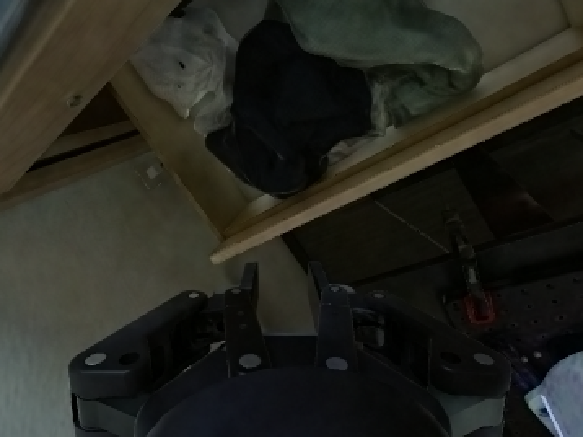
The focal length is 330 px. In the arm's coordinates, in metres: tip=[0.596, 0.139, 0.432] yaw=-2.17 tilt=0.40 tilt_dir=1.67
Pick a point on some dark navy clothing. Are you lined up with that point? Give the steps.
Dark navy clothing: at (274, 144)
Where the gripper would land: (348, 145)
Gap right in the image ≈ -0.096 m
Gap up in the image ≈ 0.009 m
Image right, in the arm's axes = (cos(yaw), sin(yaw)) = (cos(-2.17), sin(-2.17)) = (-0.564, -0.826)
Image up, in the arm's axes = (-sin(yaw), cos(yaw)) = (0.826, -0.564)
Move = gap right × image right + gap up × image up = -0.096 × (-0.564, -0.826) + 0.009 × (0.826, -0.564) = (0.062, 0.074) m
Goal = tip + move = (0.596, 0.139) + (0.062, 0.074) = (0.658, 0.213) m
Length of the move = √(0.062² + 0.074²) = 0.097 m
Lined up (within 0.02 m)? 0.097 ≥ 0.02, so no
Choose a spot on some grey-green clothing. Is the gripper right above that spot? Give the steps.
Grey-green clothing: at (336, 12)
Where the gripper would land: (348, 145)
Gap right in the image ≈ -0.023 m
Gap up in the image ≈ 0.166 m
Image right, in the arm's axes = (cos(yaw), sin(yaw)) = (cos(-2.17), sin(-2.17)) = (-0.564, -0.826)
Image up, in the arm's axes = (-sin(yaw), cos(yaw)) = (0.826, -0.564)
Move = gap right × image right + gap up × image up = -0.023 × (-0.564, -0.826) + 0.166 × (0.826, -0.564) = (0.150, -0.075) m
Goal = tip + move = (0.596, 0.139) + (0.150, -0.075) = (0.746, 0.064) m
Length of the move = √(0.150² + (-0.075)²) = 0.168 m
Lined up (within 0.02 m)? 0.168 ≥ 0.02, so no
